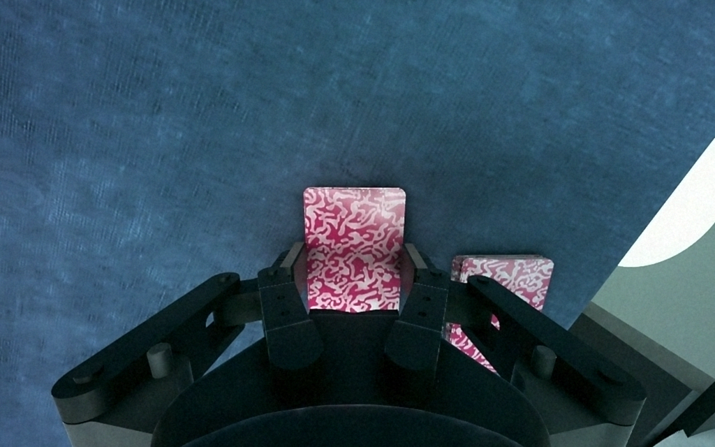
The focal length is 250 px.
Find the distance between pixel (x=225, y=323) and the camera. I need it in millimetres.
104 millimetres.
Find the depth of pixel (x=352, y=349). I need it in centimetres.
7.0 centimetres.
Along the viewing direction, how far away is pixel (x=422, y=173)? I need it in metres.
0.153 metres.
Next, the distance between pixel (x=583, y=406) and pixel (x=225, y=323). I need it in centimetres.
11.7 centimetres.
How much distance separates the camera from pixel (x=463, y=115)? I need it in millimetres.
145 millimetres.
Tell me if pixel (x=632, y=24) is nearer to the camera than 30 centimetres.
Yep.
